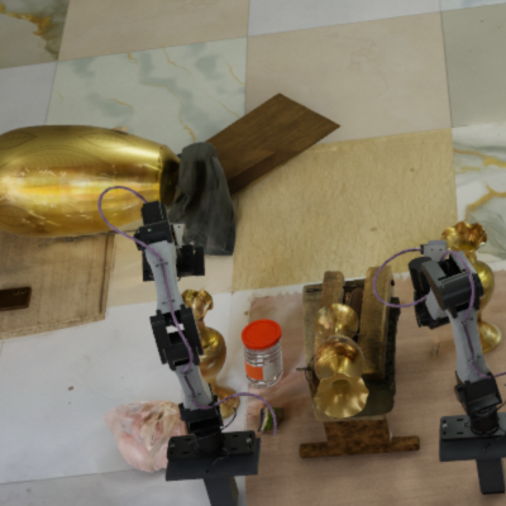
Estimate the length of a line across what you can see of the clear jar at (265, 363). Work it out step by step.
Actual span: about 8.9 cm
Endpoints: (245, 366), (281, 362)
Apparent span = sqrt((281 - 245)^2 + (366 - 362)^2) = 36 px
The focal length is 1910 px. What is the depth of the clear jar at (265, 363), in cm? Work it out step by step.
Distance = focal length * actual span / apparent span = 1910 * 8.9 / 36 = 472.2 cm
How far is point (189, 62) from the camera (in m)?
5.84
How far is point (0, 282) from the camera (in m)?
5.15
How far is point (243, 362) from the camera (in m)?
4.77
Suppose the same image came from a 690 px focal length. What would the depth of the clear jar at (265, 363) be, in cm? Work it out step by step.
Distance = focal length * actual span / apparent span = 690 * 8.9 / 36 = 170.6 cm
